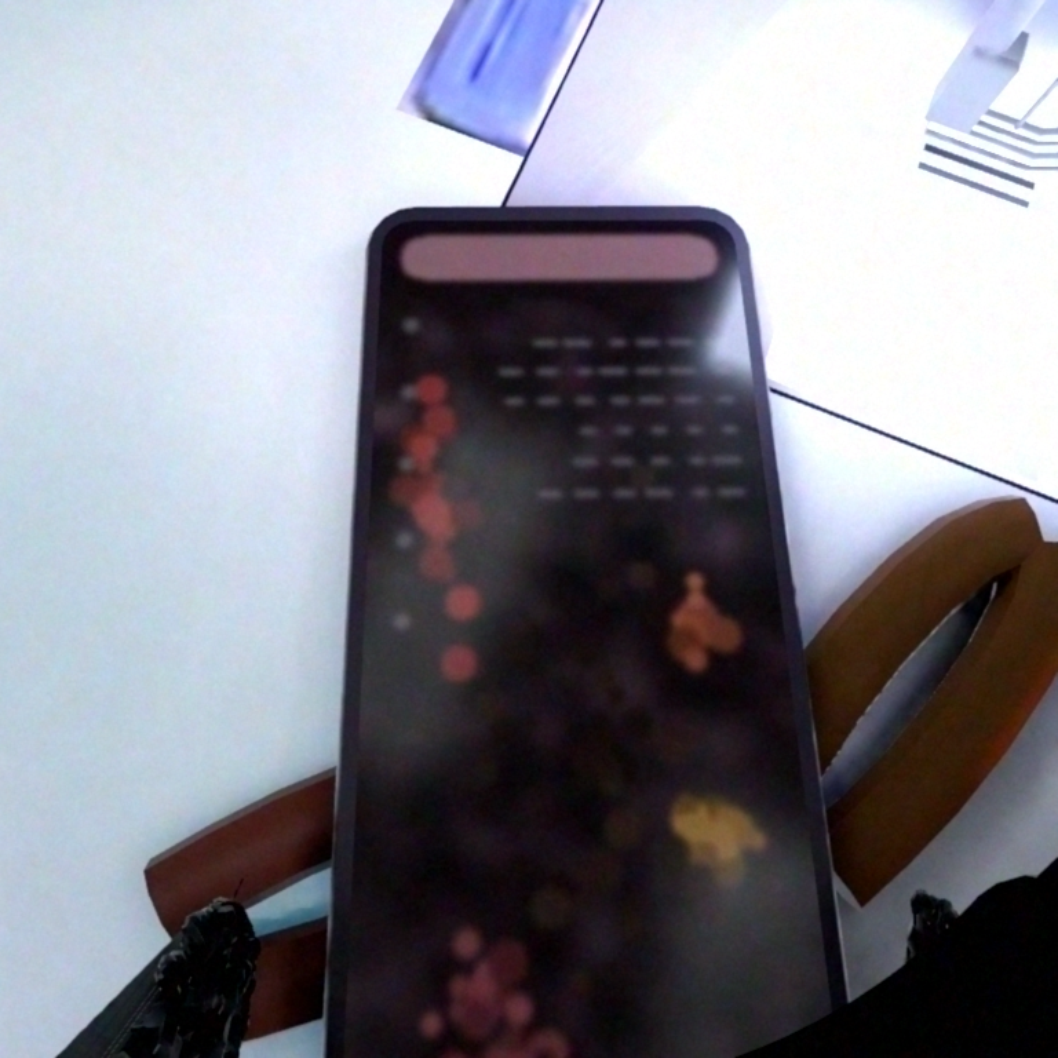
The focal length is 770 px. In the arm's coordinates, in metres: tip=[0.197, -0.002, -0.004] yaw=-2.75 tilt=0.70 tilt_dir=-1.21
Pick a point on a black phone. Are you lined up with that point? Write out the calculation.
Black phone: pixel (551, 887)
Going straight down, the gripper lands at: (572, 918)
Offset right in the image: about -0.004 m
Offset up in the image: about 0.004 m
Image right, in the arm's axes = (cos(yaw), sin(yaw)) = (cos(-2.75), sin(-2.75)) = (-0.924, -0.382)
Image up, in the arm's axes = (-sin(yaw), cos(yaw)) = (0.382, -0.924)
Move = offset right * image right + offset up * image up = -0.004 * (-0.924, -0.382) + 0.004 * (0.382, -0.924) = (0.005, -0.002) m
Goal = tip + move = (0.197, -0.002) + (0.005, -0.002) = (0.202, -0.004) m
Distance to move = sqrt(0.005^2 + (-0.002)^2) = 0.005 m
Lined up (within 0.02 m)? 0.005 < 0.02, so yes
